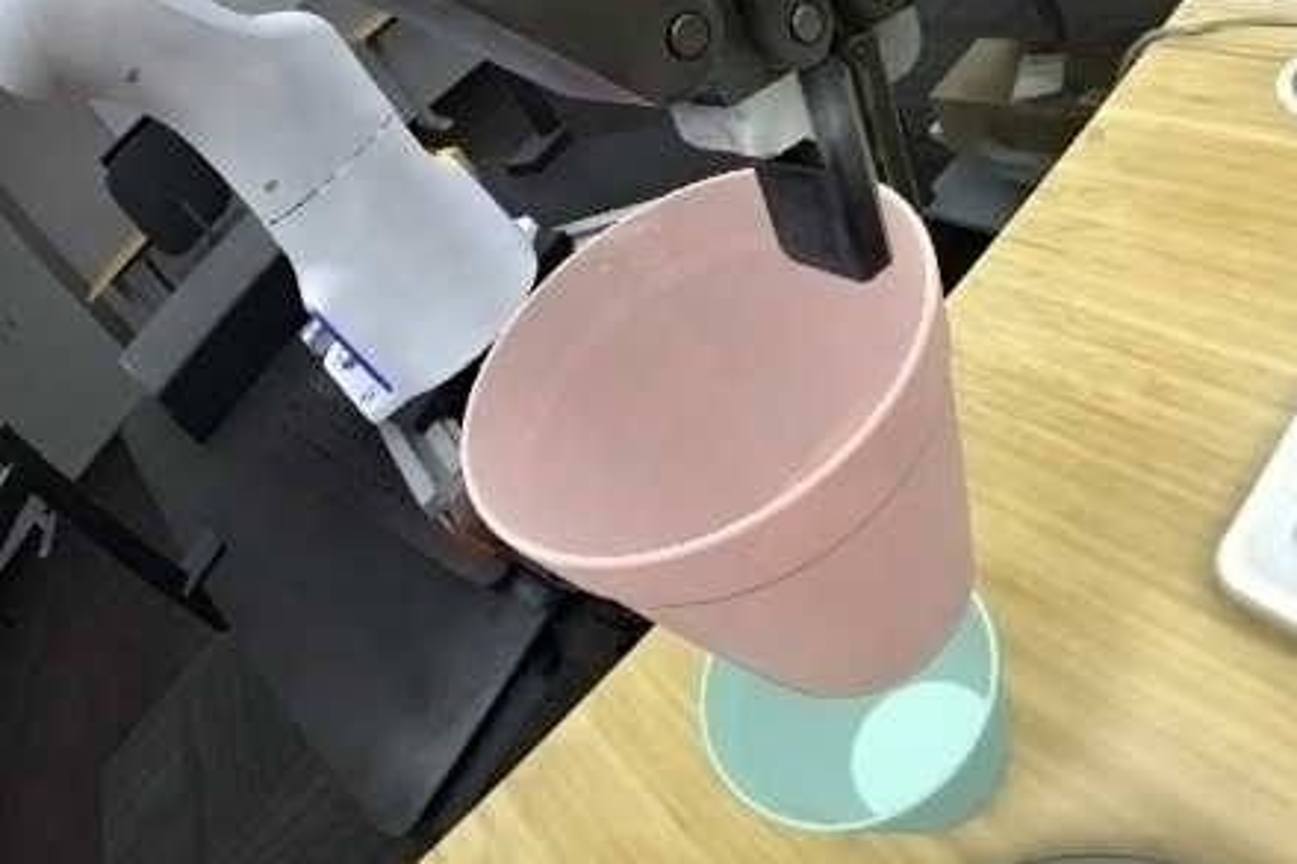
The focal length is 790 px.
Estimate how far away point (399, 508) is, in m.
0.485
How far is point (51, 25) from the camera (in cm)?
26.1
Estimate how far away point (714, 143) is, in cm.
10.9
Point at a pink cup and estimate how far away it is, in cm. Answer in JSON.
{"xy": [838, 520], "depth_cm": 9.1}
